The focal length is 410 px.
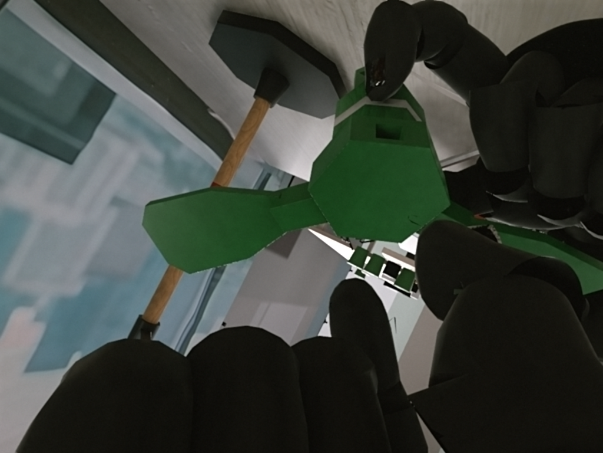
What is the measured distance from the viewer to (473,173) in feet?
0.620

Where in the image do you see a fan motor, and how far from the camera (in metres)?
(377,155), 0.126 metres

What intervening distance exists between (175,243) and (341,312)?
0.092 meters

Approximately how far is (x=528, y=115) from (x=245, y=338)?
0.432 feet

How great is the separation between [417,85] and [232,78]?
280 millimetres

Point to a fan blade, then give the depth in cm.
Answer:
(200, 216), 16.7 cm

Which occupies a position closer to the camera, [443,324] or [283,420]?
[283,420]

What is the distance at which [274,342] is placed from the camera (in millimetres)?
64

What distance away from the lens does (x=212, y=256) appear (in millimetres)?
178

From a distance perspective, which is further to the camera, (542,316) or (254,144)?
(254,144)

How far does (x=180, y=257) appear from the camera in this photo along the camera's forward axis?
18.3 cm

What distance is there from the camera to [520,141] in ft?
0.478

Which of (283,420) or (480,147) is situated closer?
(283,420)

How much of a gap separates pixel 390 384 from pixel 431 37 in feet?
0.400

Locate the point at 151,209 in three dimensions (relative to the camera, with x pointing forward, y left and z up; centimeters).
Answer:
(17.2, 6.3, 0.7)

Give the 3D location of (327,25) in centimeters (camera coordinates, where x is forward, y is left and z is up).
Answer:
(31.3, -2.0, 15.5)

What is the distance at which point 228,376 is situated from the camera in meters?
0.054

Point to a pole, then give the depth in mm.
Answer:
[275,59], 377 mm

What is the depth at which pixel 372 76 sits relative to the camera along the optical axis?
0.141 meters

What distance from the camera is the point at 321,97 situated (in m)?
0.410
